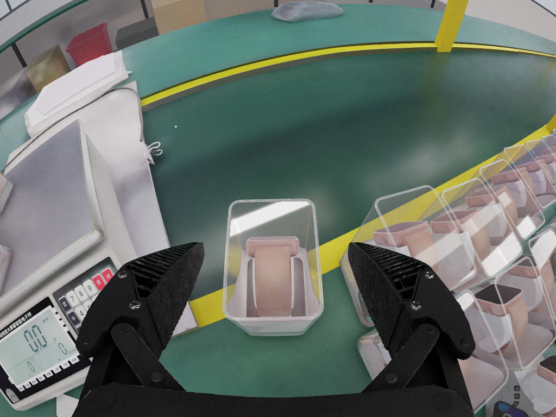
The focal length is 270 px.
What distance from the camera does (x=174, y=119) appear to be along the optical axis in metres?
0.46

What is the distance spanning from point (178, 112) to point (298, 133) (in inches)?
9.40

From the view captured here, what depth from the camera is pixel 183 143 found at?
1.411 ft

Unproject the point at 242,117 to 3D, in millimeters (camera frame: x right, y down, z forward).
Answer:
(-63, -163, 460)

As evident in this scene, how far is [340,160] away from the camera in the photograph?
1.334 feet

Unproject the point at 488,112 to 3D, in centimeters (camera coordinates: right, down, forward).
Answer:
(53.2, -24.3, 50.1)

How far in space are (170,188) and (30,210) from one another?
20.9cm

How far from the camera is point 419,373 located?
2.55 inches

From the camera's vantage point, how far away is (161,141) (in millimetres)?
435

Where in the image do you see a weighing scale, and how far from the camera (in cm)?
(50, 215), 21.7 cm

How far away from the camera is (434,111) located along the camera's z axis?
0.48 meters

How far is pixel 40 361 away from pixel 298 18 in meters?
0.95

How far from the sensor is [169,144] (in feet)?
1.41

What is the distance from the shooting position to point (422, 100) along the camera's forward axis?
50.1 cm

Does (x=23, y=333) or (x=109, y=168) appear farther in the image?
(x=109, y=168)

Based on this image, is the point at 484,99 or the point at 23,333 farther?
the point at 484,99

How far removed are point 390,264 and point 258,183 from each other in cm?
28.8

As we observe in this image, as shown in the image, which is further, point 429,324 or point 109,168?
point 109,168

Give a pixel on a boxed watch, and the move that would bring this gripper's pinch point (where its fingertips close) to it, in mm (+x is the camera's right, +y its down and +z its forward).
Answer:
(292, 295), offset (10, 35, -10)
